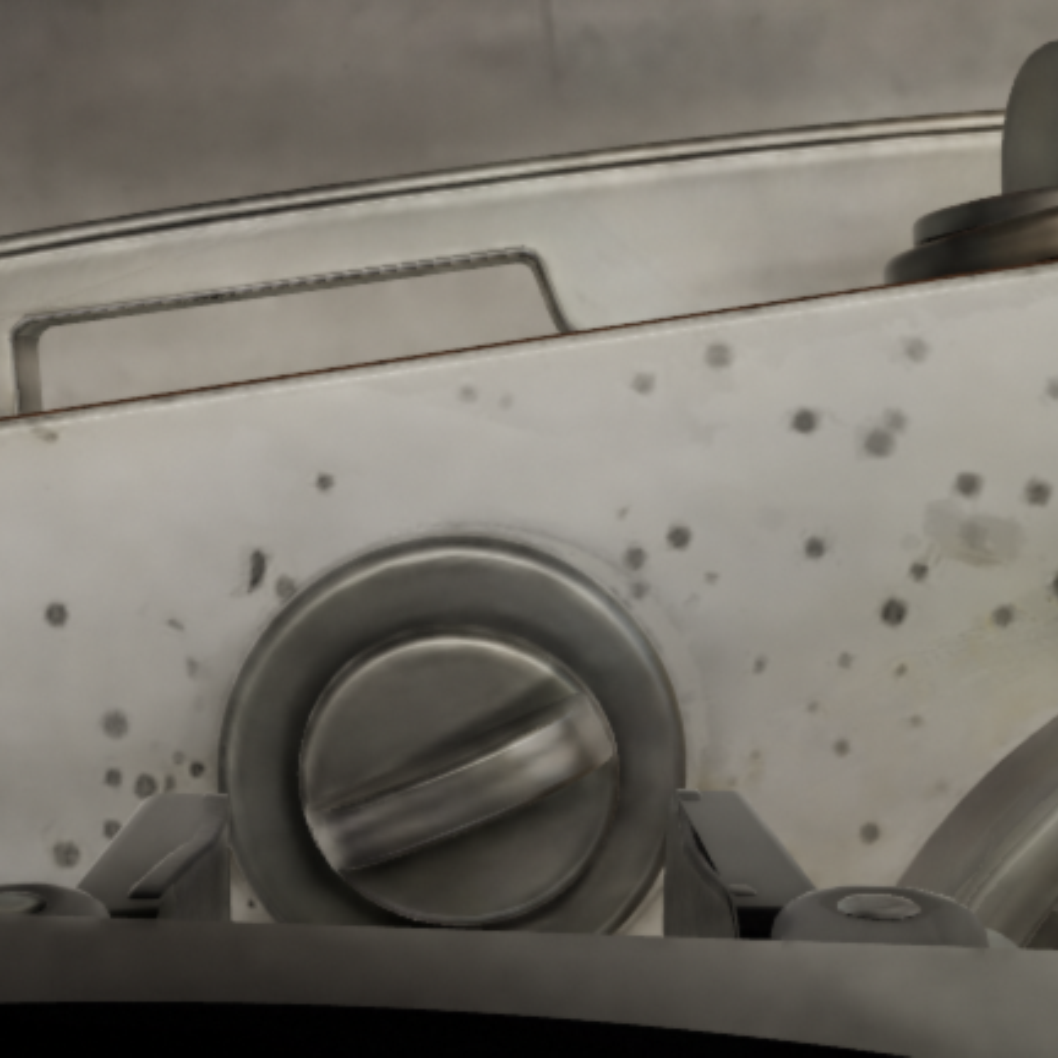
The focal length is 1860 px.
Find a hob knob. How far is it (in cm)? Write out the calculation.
Location: (442, 745)
Edge pixels: (299, 773), (619, 773)
Size in the image = 619 - 299 = 320 px
Real size ≈ 3.5 cm
Distance = focal length · real size / size in the image = 1860 · 3.5 / 320 = 20.3 cm
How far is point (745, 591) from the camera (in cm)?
21.4
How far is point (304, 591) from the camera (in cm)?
20.8
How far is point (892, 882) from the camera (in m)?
0.217
